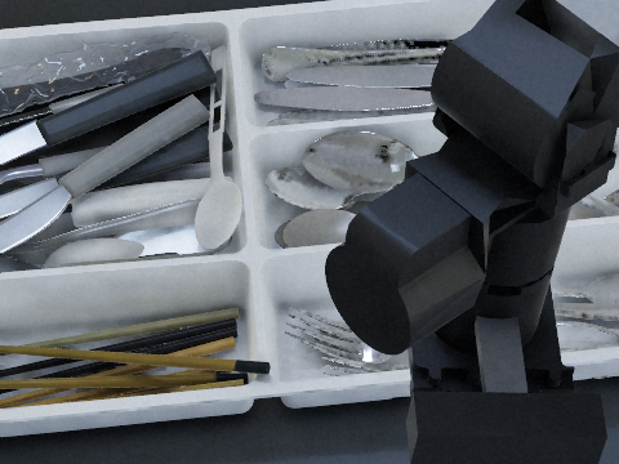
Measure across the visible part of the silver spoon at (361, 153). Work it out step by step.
Physical size ≈ 3.9 cm
Edges: (361, 130), (361, 193)
Size in pixels = 193 − 130 = 63 px
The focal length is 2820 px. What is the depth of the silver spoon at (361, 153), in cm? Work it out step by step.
Depth = focal length × physical size / size in pixels = 2820 × 3.9 / 63 = 174.6 cm
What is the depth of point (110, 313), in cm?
165.7
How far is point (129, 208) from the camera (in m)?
1.681
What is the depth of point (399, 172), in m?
1.693
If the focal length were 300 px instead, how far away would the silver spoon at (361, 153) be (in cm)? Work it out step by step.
Depth = focal length × physical size / size in pixels = 300 × 3.9 / 63 = 18.6 cm
